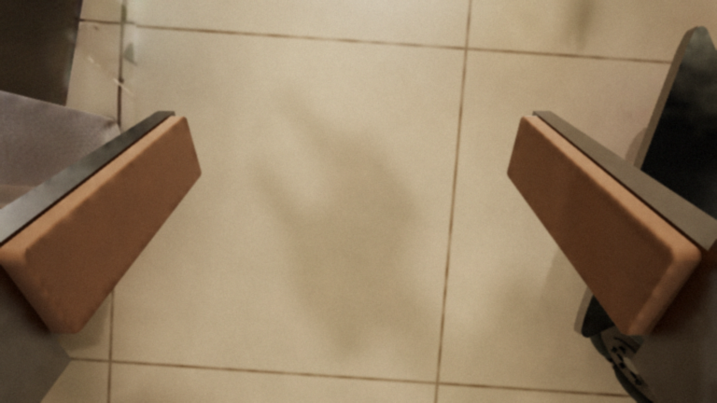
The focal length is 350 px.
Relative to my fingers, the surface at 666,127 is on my right.
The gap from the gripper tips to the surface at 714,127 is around 14.4 inches.
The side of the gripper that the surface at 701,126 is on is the right.
